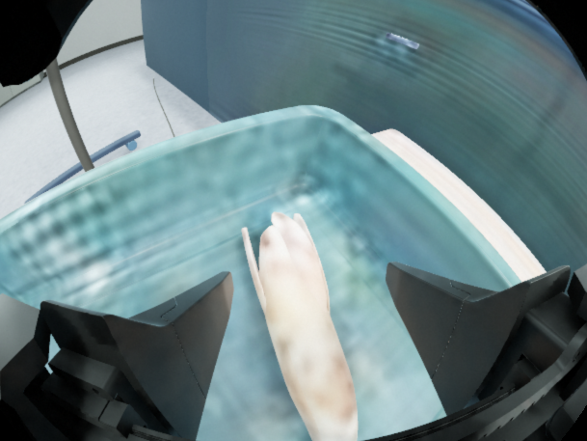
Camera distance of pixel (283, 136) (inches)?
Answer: 6.6 in
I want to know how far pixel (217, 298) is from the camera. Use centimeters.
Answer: 8.5 cm
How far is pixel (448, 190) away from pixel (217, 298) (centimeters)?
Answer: 28.6 cm
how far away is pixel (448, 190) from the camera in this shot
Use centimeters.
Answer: 25.4 cm
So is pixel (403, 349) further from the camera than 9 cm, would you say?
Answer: yes
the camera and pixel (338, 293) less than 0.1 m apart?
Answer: no
